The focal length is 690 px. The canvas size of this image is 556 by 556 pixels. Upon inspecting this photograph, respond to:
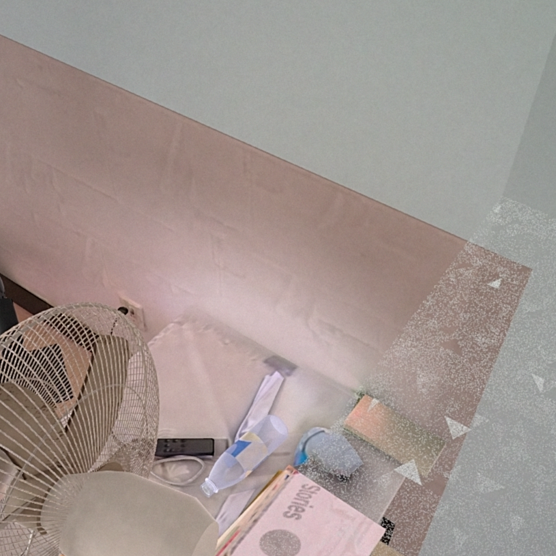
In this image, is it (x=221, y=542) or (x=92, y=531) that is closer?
(x=92, y=531)

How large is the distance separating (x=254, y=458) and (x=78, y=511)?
0.54m

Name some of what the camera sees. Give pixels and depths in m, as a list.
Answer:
- table fan (112,543): 0.770 m
- black remote control (194,444): 1.348 m

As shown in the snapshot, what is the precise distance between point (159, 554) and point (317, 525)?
0.48m

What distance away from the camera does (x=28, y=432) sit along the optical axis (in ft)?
2.62

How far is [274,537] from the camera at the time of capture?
3.791 ft

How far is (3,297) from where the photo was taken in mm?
1179

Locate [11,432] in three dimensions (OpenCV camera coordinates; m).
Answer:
(-0.295, 0.172, 0.777)

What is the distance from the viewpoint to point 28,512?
82.6 cm

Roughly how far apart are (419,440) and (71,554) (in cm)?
76.1

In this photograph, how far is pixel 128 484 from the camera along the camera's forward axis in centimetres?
81.5

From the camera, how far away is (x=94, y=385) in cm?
92.2

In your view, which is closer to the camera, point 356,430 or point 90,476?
point 90,476

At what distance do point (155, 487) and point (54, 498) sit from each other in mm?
120

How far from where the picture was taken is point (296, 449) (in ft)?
4.39

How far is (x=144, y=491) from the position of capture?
0.81 meters

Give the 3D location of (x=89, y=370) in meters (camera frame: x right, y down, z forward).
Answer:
(-0.245, 0.121, 0.908)

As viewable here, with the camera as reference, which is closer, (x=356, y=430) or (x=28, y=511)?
(x=28, y=511)
